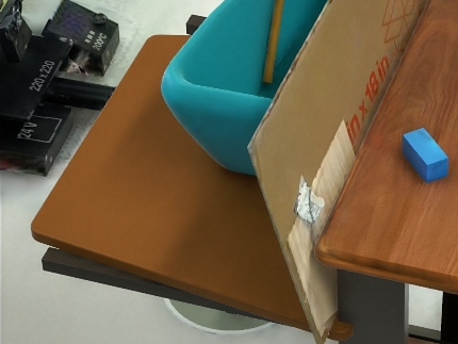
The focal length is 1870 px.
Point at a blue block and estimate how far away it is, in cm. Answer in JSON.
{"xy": [436, 160], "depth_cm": 215.4}
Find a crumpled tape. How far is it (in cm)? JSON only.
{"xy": [311, 210], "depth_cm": 211.4}
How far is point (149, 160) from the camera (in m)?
2.411
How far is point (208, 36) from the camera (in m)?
2.364
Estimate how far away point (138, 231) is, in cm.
231.2
